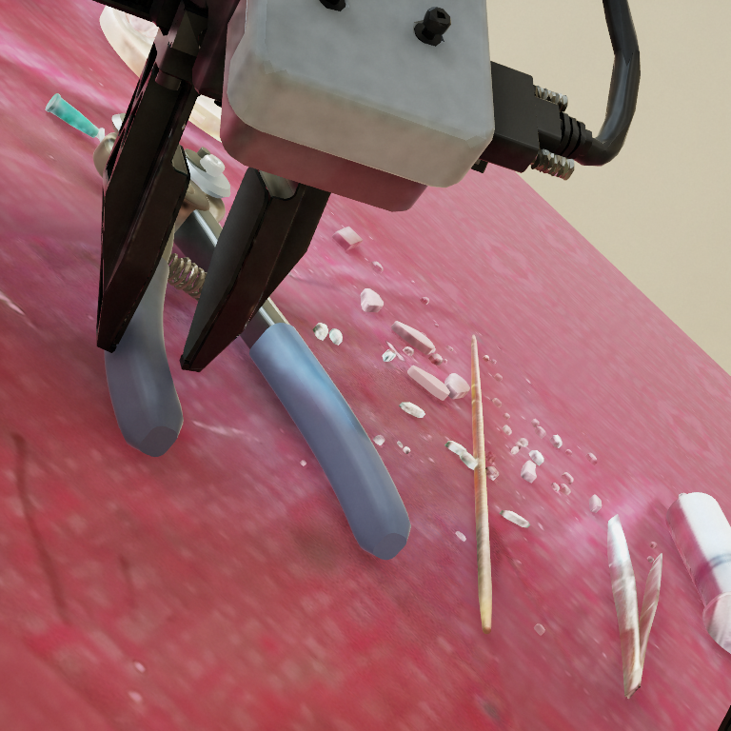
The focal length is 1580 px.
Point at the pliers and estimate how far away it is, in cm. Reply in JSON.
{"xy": [270, 354], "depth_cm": 45.3}
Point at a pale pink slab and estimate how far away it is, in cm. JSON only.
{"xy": [414, 335], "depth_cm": 58.4}
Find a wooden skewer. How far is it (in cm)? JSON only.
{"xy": [481, 524], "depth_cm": 47.9}
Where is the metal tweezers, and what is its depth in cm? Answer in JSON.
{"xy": [627, 602], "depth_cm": 51.0}
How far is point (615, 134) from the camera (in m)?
0.33
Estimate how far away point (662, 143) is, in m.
1.57
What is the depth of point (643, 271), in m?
1.60
